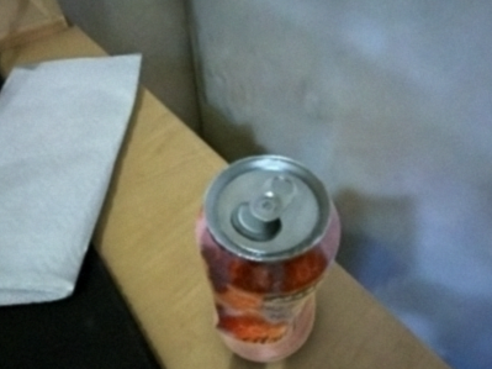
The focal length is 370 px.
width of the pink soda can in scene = 57 mm
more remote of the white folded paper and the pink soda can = The white folded paper
